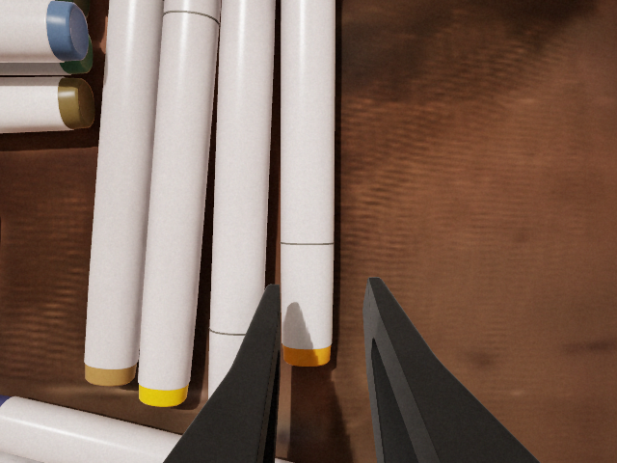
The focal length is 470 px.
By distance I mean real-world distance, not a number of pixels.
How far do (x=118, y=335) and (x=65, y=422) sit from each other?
32 millimetres

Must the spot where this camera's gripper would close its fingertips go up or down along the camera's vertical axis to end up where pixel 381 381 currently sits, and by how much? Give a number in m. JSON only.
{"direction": "down", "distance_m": 0.019}

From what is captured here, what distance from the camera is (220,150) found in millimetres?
134

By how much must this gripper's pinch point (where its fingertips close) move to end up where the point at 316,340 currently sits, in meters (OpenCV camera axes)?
(-0.001, 0.015, 0.013)

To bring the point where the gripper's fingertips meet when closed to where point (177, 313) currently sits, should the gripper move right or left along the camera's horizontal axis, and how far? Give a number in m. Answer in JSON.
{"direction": "left", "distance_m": 0.042}

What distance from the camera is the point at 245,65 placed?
0.131 m

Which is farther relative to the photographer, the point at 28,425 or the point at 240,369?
the point at 28,425

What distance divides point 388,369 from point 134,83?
10.2cm

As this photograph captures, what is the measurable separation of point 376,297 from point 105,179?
0.083 metres

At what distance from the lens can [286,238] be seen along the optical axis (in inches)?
5.35

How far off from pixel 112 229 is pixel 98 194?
0.011 metres

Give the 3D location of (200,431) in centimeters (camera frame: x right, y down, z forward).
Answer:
(-1.7, 3.2, 7.4)

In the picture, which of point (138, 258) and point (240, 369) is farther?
point (138, 258)

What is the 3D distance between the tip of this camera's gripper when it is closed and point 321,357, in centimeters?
2.5

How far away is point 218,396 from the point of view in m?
0.081

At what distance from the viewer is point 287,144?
134 millimetres

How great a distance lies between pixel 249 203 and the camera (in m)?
0.133

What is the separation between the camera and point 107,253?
0.133m

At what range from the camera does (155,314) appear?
0.134 m

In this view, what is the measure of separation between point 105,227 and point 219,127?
44 millimetres

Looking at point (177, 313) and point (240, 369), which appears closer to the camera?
point (240, 369)

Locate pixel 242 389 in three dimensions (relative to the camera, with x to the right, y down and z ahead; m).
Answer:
(-0.012, 0.028, 0.083)

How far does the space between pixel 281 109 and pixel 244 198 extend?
28 mm

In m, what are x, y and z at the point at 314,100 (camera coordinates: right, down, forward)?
(0.002, -0.037, 0.132)

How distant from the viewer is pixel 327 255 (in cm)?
13.6
